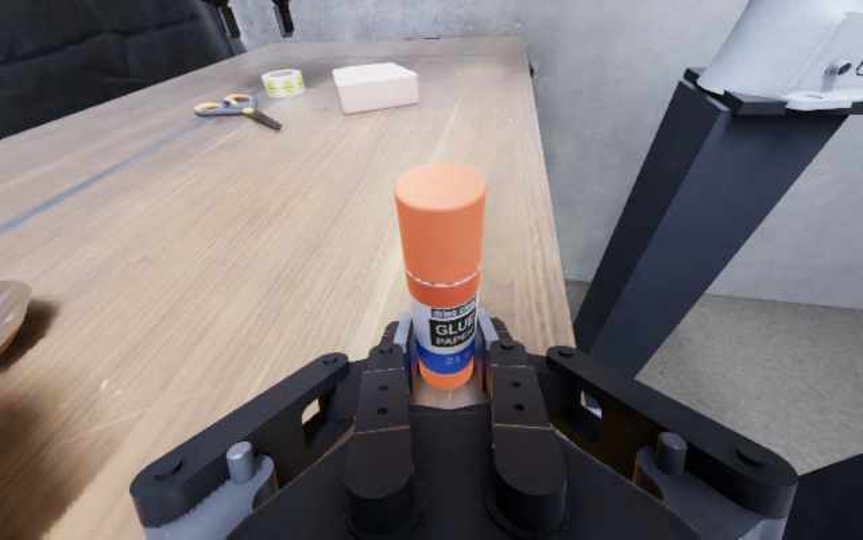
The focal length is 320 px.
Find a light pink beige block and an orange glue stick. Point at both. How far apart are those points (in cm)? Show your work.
Light pink beige block: at (387, 95), depth ≈ 44.7 cm
Orange glue stick: at (456, 313), depth ≈ 11.2 cm
Offset across the image ≈ 27.1 cm
Depth offset = 44.7 − 11.2 = 33.5 cm
Total distance = √(offset across the image² + depth offset²) = √(27.1² + 33.5²) = 43.1 cm
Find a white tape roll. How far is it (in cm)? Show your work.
Location: (274, 83)
Opposite edges: (265, 88), (301, 79)
Size in pixels = √((301 − 265)² + (88 − 79)²) = 37 px
Physical size ≈ 6.0 cm
Distance from the camera = focal length × physical size ÷ size in pixels = 320 × 6.0 ÷ 37 = 51.9 cm
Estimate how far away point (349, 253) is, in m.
0.231
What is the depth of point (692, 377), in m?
1.045
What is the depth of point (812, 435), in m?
0.906
